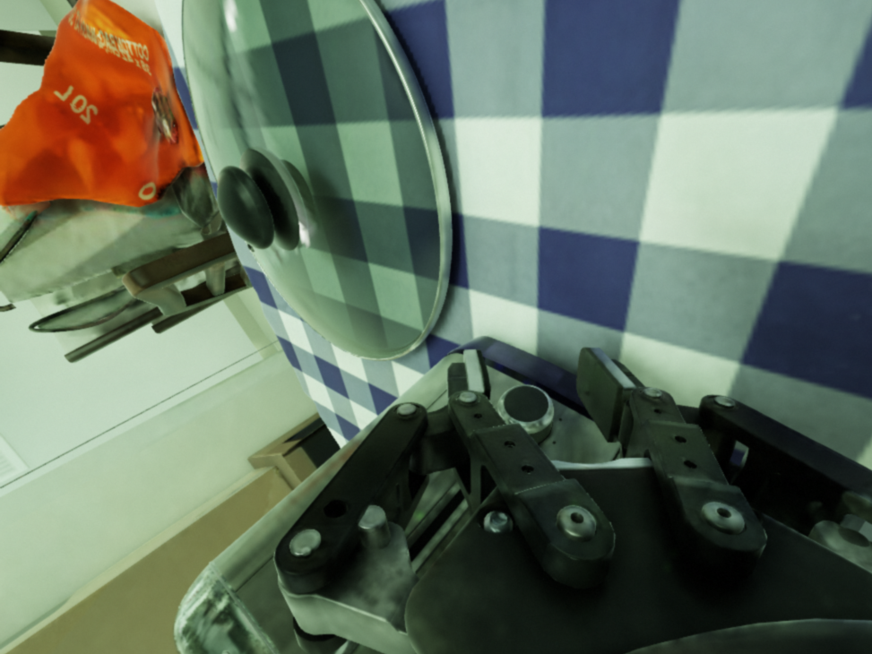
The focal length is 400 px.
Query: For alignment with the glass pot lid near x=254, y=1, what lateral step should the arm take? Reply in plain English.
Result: 122 millimetres to the left.
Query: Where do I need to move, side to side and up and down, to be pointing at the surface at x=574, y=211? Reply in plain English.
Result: Move 18 millimetres to the right and 60 millimetres up to align with the surface at x=574, y=211.
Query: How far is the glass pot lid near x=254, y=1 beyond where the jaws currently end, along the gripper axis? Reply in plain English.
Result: It's 94 millimetres.
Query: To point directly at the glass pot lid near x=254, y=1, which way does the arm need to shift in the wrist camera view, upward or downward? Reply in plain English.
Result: Head up to aim at the glass pot lid near x=254, y=1.
